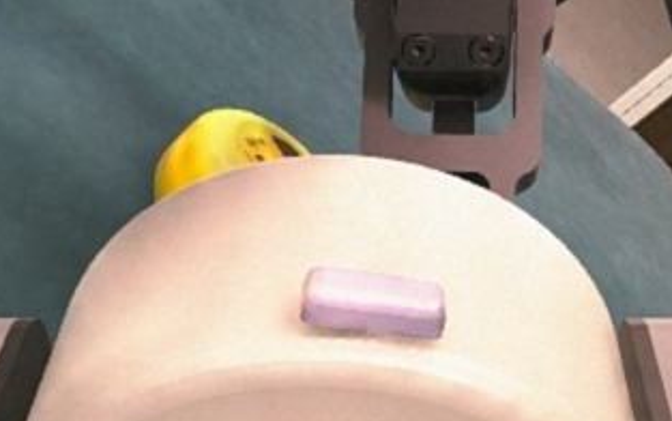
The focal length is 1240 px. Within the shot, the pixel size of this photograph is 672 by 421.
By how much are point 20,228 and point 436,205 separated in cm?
29.5

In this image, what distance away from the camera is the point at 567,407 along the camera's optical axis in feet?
0.295

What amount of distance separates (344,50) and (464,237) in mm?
535

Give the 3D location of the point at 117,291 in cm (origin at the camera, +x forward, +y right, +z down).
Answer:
(10.2, -1.8, 0.6)

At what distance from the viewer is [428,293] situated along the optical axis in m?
0.086

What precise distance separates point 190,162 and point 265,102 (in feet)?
0.408

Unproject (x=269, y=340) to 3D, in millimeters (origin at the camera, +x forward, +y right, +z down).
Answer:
(87, -5, 9)

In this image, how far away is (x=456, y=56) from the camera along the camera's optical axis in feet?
0.727

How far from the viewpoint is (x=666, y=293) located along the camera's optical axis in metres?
0.745

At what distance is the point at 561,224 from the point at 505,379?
61.5 cm

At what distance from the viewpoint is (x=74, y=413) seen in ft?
0.298

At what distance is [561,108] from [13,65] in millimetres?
473

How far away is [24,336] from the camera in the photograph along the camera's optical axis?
0.112m

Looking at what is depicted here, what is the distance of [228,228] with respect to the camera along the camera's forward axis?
0.100 metres

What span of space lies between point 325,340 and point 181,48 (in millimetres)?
438

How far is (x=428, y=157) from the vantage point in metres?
0.231

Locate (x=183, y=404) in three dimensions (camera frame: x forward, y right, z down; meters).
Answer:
(0.088, -0.011, 0.014)

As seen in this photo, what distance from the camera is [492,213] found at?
10.5cm
